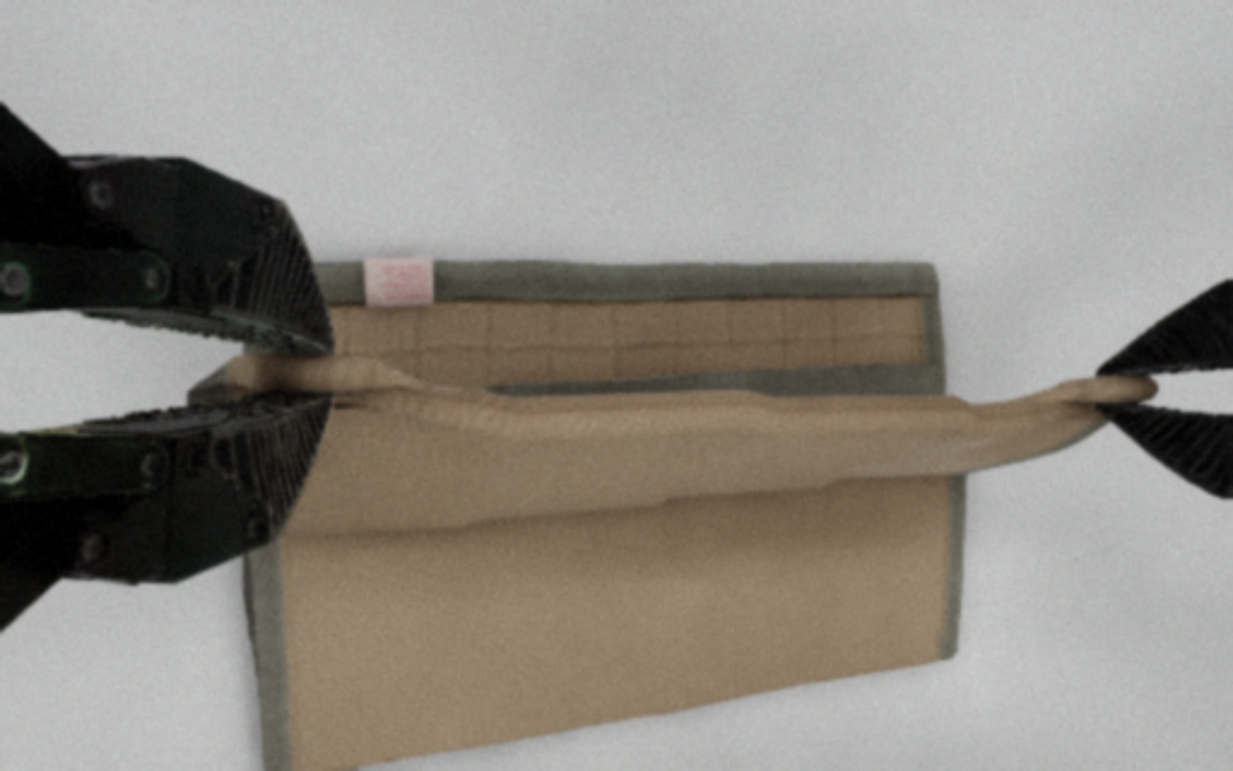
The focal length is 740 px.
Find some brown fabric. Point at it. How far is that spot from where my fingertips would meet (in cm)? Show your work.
Where the fingertips would meet: pixel (309, 371), depth ≈ 19.6 cm
Brown fabric: pixel (632, 567), depth ≈ 32.4 cm
Ahead = object depth − fingertip depth = 32.4 − 19.6 = 12.8 cm
Right of the fingertips ≈ 8.9 cm
Down from the fingertips ≈ 8.4 cm
Straight-line distance = √(ahead² + right² + down²) = √(12.8² + 8.9² + 8.4²) = 17.7 cm
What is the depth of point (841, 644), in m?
0.36
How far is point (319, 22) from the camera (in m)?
0.29
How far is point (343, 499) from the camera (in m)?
0.25
